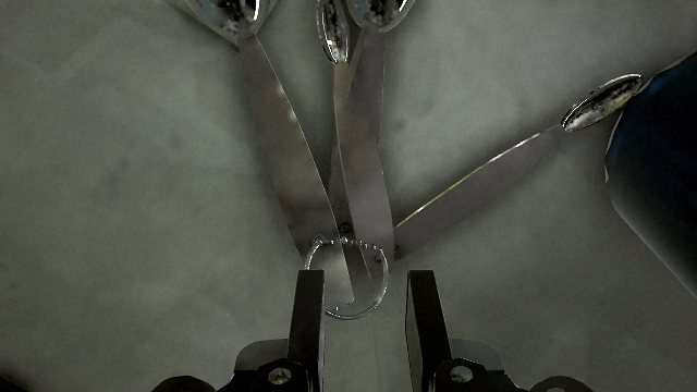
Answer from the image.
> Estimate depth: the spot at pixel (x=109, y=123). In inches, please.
8.0 inches
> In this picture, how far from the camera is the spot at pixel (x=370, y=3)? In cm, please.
17.8 centimeters
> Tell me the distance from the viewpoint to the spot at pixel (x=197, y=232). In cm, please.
22.3 centimeters
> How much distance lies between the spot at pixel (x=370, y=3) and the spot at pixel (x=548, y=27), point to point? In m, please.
0.059 meters
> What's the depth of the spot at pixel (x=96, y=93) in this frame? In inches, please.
7.8 inches
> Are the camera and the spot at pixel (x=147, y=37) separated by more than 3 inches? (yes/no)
yes
